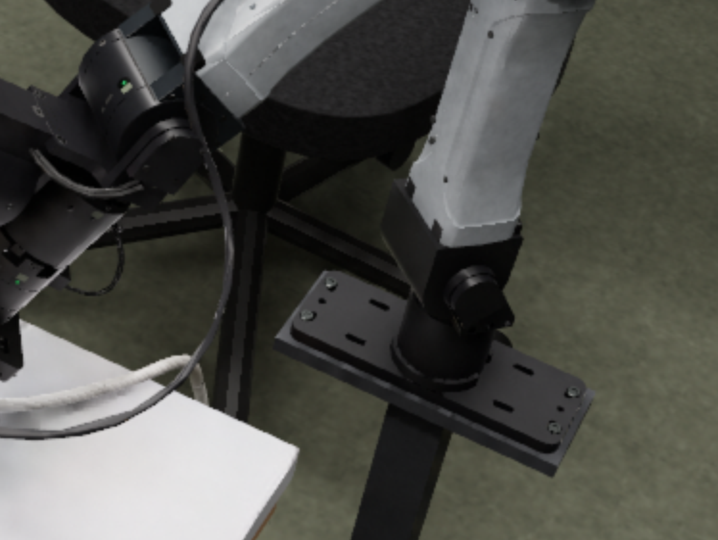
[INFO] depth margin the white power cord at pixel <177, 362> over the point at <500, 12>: 0.19 m
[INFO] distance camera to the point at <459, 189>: 1.16 m
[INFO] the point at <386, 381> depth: 1.30 m
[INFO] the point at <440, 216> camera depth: 1.17 m
